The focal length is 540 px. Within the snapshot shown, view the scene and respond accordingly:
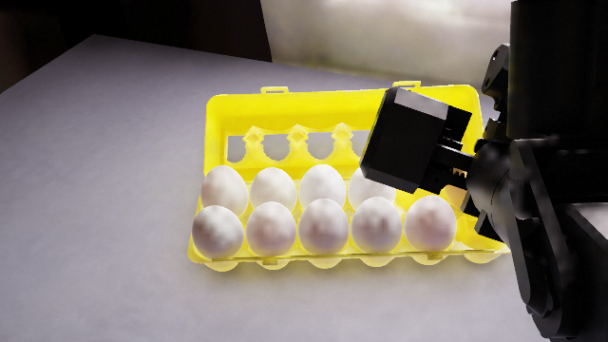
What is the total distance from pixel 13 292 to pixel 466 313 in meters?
0.370

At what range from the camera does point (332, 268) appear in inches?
18.00

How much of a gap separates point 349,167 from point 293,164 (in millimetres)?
56

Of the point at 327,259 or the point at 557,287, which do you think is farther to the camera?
the point at 327,259

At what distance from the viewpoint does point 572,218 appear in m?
0.181

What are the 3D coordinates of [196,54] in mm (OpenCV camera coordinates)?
(-152, -164, 770)

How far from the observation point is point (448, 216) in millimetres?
421

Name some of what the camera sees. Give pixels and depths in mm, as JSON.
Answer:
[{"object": "white egg", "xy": [214, 223], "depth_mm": 423}]

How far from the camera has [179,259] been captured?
474 millimetres

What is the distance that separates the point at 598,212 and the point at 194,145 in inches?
18.82

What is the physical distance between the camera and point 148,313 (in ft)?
1.418

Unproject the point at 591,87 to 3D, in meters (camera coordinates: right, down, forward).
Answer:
(0.110, -0.032, 0.209)

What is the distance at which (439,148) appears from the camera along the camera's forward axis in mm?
343

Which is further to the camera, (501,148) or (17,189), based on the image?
(17,189)

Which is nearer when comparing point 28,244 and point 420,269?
point 420,269

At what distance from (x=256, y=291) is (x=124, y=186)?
0.199 metres

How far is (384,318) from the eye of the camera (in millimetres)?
416

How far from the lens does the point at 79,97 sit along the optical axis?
0.697m
